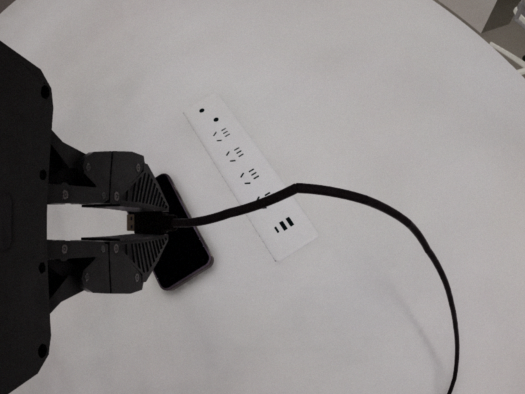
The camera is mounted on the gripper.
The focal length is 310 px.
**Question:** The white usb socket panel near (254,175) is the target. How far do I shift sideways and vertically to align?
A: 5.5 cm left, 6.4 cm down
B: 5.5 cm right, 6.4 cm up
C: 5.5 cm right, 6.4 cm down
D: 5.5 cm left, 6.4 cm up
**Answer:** B

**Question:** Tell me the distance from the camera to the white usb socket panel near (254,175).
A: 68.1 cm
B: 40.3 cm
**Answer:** B

